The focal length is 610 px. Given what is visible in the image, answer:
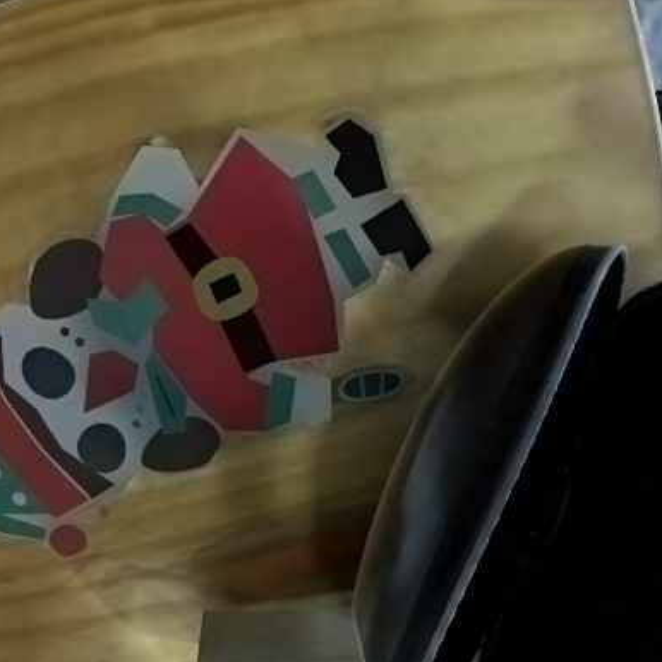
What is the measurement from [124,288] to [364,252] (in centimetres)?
6.5

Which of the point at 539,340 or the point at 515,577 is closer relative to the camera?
the point at 539,340

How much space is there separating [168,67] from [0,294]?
0.249 feet

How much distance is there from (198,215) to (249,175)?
0.017 m

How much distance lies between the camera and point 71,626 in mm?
175

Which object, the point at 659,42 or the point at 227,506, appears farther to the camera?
the point at 659,42

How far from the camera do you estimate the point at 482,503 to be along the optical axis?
114 millimetres

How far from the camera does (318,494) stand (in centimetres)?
17.9

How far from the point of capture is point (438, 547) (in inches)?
4.67

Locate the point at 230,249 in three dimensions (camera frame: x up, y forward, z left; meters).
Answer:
(0.021, 0.159, 0.026)

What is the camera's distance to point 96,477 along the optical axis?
16.6 cm

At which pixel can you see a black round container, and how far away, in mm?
[522, 487], 178 mm

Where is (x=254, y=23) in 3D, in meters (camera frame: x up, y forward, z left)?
(0.081, 0.147, 0.020)

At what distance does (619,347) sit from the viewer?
0.173m

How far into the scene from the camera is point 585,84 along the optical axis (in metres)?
0.166

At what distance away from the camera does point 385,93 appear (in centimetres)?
15.7

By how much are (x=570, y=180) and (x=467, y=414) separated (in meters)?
0.090

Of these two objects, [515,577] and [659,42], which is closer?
[515,577]
